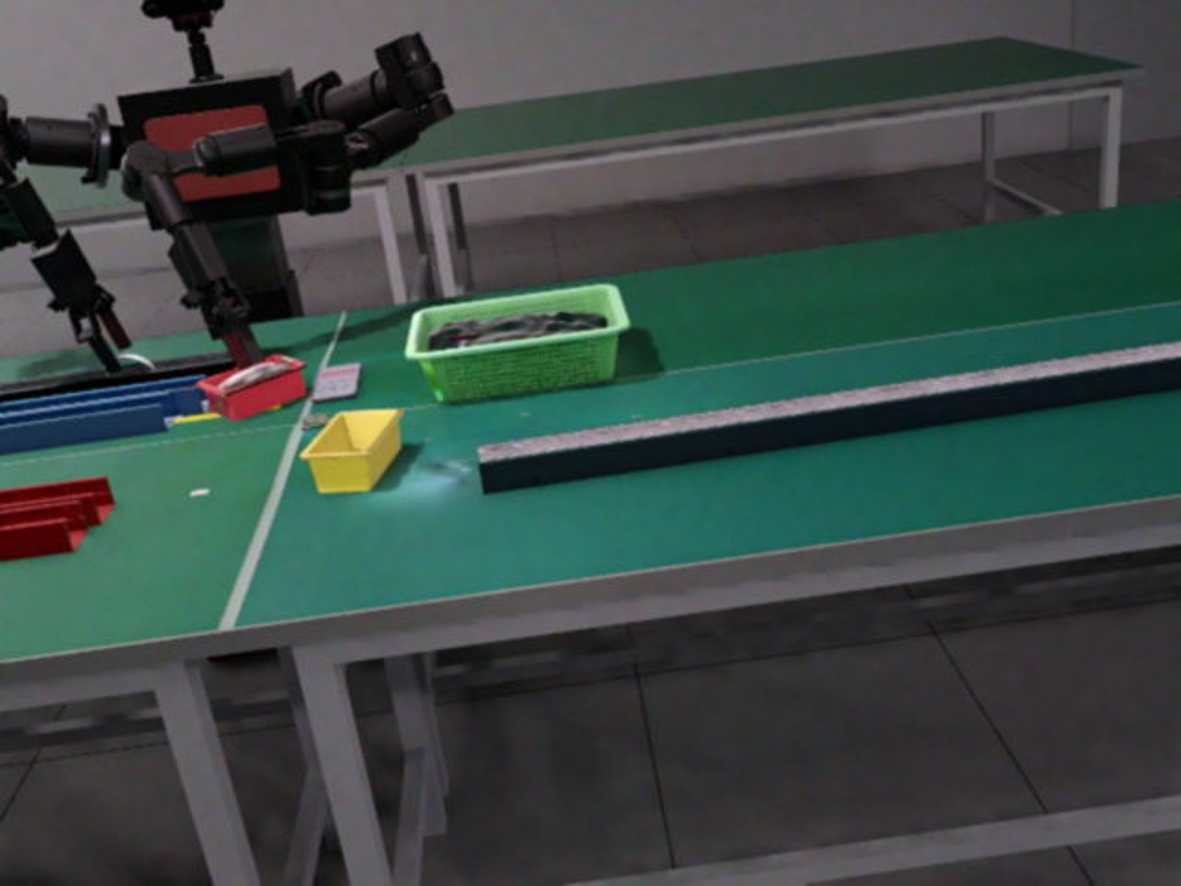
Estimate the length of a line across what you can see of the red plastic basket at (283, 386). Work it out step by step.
Physical size ≈ 15.1 cm
Edges: (208, 404), (300, 372)
Size in pixels = √((300 - 208)² + (404 - 372)²) = 97 px
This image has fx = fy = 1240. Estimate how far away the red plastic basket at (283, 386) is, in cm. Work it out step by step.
Depth = focal length · physical size / size in pixels = 1240 · 15.1 / 97 = 193.0 cm
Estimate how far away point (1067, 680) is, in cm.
227.9
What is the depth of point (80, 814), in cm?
226.1
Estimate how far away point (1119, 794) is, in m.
1.99
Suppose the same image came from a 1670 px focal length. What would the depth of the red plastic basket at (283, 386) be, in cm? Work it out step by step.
Depth = focal length · physical size / size in pixels = 1670 · 15.1 / 97 = 260.0 cm
